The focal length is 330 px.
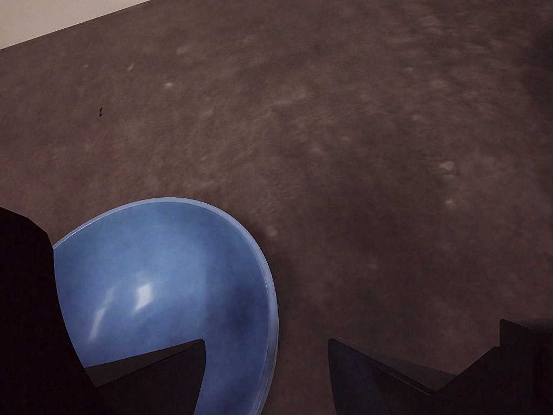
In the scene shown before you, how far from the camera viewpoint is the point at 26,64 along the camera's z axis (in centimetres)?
45.6

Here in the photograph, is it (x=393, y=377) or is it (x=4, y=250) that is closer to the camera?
(x=4, y=250)

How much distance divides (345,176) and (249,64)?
7.28 inches

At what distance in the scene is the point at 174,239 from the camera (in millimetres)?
190

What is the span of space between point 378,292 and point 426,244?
4.1 cm

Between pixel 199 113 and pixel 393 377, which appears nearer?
pixel 393 377

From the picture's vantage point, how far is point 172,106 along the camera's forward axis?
0.32m

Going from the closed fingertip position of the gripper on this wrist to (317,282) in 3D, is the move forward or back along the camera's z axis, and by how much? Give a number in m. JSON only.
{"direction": "forward", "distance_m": 0.085}

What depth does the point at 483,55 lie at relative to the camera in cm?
27.6

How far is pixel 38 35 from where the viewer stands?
0.51 m

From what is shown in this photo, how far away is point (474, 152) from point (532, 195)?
0.04 metres

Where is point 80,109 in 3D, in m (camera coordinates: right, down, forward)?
(-0.211, -0.105, 0.356)

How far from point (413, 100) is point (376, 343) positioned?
190mm

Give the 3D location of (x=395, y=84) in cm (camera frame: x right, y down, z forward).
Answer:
(10.0, -10.3, 27.7)

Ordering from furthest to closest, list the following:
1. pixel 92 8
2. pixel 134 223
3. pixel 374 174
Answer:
1. pixel 92 8
2. pixel 374 174
3. pixel 134 223

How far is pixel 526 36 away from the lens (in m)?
0.28

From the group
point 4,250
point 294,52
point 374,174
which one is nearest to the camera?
point 4,250

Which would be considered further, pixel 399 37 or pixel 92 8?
pixel 92 8

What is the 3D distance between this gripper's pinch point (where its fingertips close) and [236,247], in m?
0.07

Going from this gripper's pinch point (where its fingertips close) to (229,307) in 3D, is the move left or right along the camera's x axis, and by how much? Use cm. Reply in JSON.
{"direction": "left", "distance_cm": 2.3}

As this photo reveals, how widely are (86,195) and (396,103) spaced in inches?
10.40

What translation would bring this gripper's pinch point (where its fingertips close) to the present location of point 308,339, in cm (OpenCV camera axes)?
(2.0, 2.2, 6.9)

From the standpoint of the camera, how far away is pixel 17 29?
500 mm

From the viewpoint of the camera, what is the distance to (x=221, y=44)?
378 millimetres

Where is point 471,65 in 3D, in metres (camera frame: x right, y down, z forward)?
(0.161, -0.117, 0.272)

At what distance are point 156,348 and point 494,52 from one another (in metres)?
0.34

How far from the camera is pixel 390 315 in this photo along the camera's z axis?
17.2 cm
